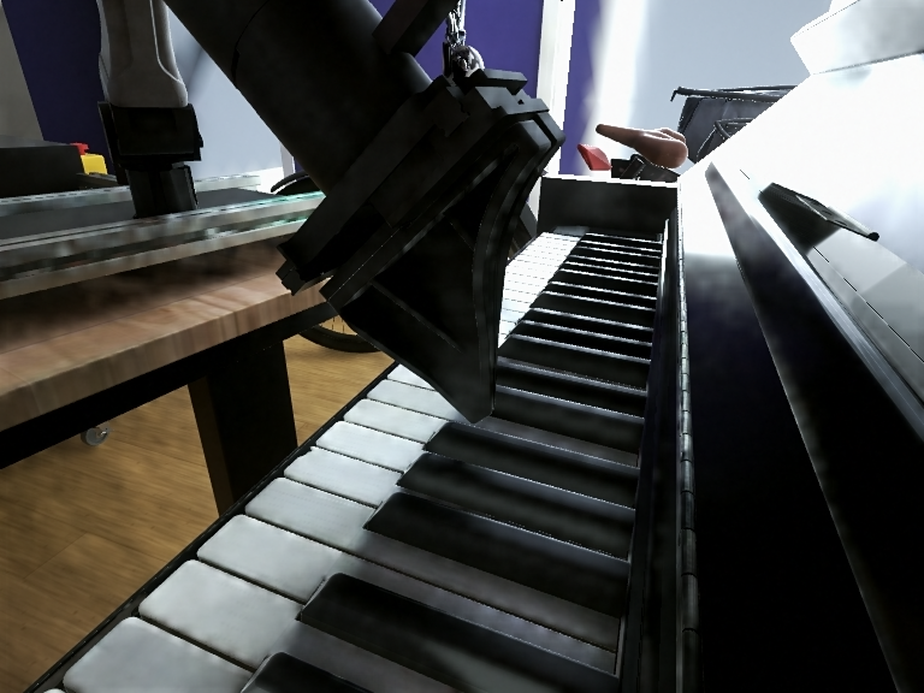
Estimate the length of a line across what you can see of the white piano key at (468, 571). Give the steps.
True size ~ 14.2 cm
Edge pixels: (259, 493), (618, 627)
Apparent size = sqrt((618 - 259)**2 + (627 - 493)**2) = 383 px
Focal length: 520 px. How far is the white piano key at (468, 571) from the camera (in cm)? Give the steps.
Distance from the camera = focal length * true size / apparent size = 520 * 14.2 / 383 = 19.3 cm
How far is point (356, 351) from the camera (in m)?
1.97
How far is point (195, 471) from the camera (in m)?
1.35
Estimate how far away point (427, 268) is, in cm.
19.9
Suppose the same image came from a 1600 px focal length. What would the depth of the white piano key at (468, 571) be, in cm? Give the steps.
Distance from the camera = focal length * true size / apparent size = 1600 * 14.2 / 383 = 59.3 cm
